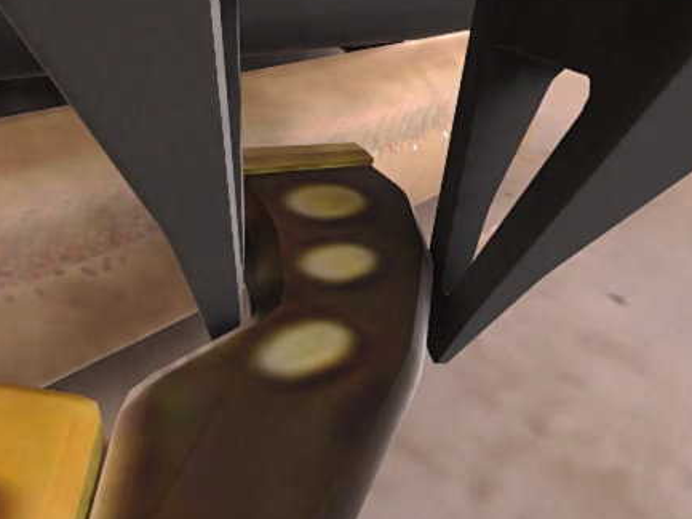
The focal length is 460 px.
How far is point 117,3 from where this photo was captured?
4.2 cm

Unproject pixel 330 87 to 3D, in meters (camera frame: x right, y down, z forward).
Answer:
(-0.003, -0.066, 0.202)

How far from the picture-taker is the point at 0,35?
206 mm

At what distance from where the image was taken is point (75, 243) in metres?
0.140

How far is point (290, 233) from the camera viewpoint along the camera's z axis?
92 mm

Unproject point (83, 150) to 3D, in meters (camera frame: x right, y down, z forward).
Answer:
(-0.070, -0.027, 0.151)

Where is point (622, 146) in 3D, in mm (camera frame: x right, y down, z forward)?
(34, -13, 53)

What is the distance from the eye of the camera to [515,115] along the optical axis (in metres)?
0.094

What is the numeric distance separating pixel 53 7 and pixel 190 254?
28 millimetres

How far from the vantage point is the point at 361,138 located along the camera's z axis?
19.9 centimetres

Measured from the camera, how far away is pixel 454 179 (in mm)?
97

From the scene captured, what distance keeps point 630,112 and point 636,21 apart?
0.011m

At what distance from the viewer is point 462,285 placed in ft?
0.281

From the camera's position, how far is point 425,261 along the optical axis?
0.312ft

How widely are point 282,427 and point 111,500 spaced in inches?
0.76

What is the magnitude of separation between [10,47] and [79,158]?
9.2 centimetres

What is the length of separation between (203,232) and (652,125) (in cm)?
5.5

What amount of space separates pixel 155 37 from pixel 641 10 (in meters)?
0.051
